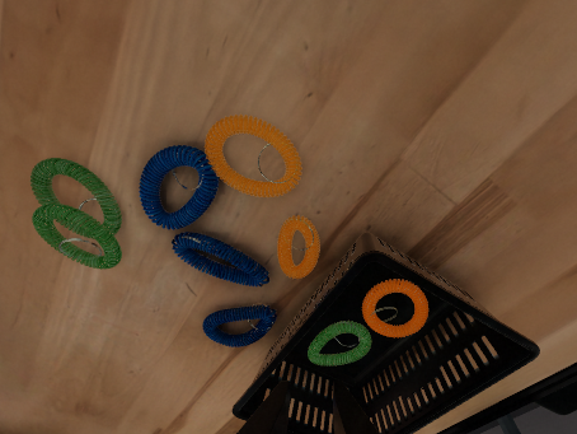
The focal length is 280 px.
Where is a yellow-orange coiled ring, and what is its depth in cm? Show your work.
Location: (214, 153)
Edges: (208, 131), (297, 181)
Span in the image = √((297 − 208)² + (181 − 131)²) = 102 px
Actual span ≈ 5.0 cm
Distance from the camera = focal length × actual span ÷ span in the image = 280 × 5.0 ÷ 102 = 13.7 cm
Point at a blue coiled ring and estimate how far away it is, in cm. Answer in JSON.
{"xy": [184, 154], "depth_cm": 14.5}
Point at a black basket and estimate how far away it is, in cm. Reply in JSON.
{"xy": [322, 309], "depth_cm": 13.4}
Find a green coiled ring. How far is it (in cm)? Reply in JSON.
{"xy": [98, 229], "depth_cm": 16.2}
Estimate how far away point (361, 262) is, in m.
0.12
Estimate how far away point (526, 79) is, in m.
0.13
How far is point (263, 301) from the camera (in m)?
0.21
